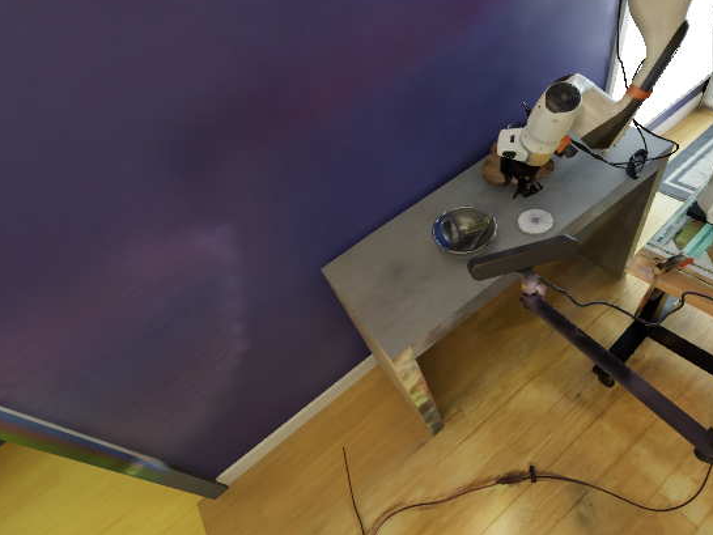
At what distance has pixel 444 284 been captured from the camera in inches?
46.02

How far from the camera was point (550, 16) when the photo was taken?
4.145 feet

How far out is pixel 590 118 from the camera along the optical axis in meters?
0.778

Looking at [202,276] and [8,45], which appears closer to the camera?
[8,45]

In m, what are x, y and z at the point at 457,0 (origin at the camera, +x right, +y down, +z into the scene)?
(0.280, -0.735, 1.058)

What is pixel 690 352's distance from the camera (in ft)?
4.548

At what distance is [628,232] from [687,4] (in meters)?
1.136

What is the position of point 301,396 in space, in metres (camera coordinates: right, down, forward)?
(-0.230, 0.560, 1.741)

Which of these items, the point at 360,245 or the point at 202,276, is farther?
the point at 360,245

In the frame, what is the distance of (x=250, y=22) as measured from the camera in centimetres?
84.7

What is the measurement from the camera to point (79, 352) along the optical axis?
1076mm

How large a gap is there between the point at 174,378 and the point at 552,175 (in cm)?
140.9

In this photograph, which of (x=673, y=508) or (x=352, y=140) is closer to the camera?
(x=352, y=140)

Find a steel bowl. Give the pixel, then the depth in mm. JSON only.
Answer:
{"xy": [466, 212], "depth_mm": 1245}

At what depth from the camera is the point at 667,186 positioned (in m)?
2.003

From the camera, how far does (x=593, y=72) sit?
156.0 cm

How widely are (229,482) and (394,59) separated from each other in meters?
1.785

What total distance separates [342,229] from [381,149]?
0.939ft
